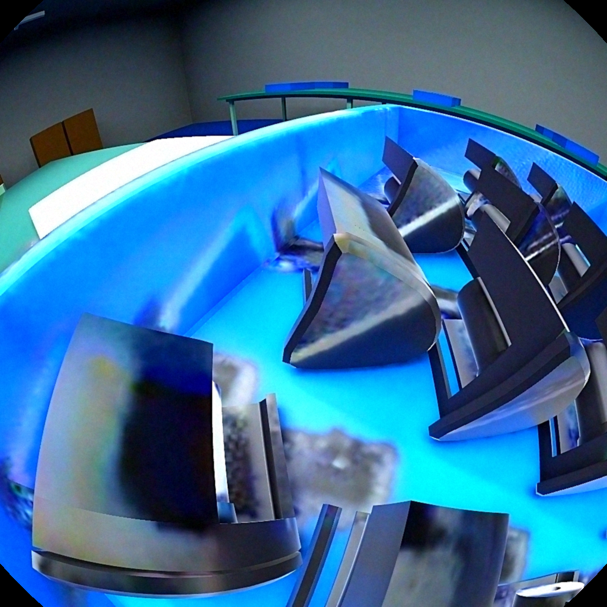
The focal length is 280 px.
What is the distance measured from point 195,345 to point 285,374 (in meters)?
0.05

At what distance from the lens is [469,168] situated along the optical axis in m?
0.25

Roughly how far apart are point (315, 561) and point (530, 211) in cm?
15.3

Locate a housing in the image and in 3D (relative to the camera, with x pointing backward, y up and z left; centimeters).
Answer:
[529, 339], at (-5.2, -0.9, -5.6)

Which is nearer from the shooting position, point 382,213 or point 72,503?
point 72,503

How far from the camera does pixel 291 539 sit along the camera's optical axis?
0.05m

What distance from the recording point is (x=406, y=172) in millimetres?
117

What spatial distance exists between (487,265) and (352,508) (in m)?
0.09

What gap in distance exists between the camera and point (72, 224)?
62mm

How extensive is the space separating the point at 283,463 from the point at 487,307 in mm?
86

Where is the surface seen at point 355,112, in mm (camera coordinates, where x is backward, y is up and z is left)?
(-171, 144, -39)

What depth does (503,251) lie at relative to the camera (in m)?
0.07

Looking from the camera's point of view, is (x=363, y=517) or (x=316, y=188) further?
(x=316, y=188)

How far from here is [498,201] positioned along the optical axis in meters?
0.12

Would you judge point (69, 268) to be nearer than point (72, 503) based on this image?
No

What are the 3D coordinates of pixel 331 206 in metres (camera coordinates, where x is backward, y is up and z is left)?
(-0.073, 0.027, -0.008)

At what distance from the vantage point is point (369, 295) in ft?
0.24

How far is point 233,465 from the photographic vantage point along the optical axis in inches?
2.98
